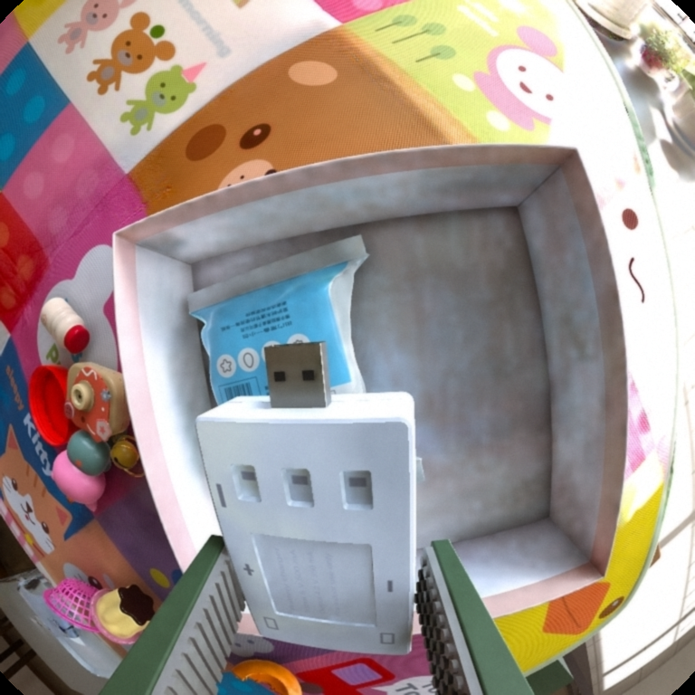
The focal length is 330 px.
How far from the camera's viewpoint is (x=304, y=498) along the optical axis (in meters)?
0.06

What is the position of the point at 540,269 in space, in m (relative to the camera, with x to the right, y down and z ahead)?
(0.102, -0.041, 0.149)

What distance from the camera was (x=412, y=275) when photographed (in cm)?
16.4

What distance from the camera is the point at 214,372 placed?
12.9 cm

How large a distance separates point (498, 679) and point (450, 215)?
0.606 feet

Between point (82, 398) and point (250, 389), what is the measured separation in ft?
0.45

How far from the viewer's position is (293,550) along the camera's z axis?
0.06m

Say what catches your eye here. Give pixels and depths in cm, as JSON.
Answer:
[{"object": "pink toy piglet", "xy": [69, 471], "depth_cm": 15.8}, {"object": "white usb charger", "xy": [349, 518], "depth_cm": 5.7}, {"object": "orange plastic toy shell", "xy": [257, 667], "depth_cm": 16.7}, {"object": "pink plastic toy", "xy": [90, 591], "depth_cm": 18.5}, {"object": "yellow pudding toy", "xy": [120, 621], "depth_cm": 15.4}, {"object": "small white toy bottle", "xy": [54, 319], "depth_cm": 16.3}]

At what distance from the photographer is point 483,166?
111 millimetres

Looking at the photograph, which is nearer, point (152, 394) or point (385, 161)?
point (385, 161)

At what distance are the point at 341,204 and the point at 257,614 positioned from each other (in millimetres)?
156

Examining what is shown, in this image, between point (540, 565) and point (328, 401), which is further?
point (540, 565)

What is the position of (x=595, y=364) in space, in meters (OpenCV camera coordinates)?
(0.107, 0.007, 0.113)

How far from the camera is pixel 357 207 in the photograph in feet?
0.47

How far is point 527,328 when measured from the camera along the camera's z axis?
16.0cm

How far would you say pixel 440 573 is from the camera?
6.1cm

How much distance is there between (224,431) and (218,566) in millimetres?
36

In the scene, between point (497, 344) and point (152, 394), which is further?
point (497, 344)
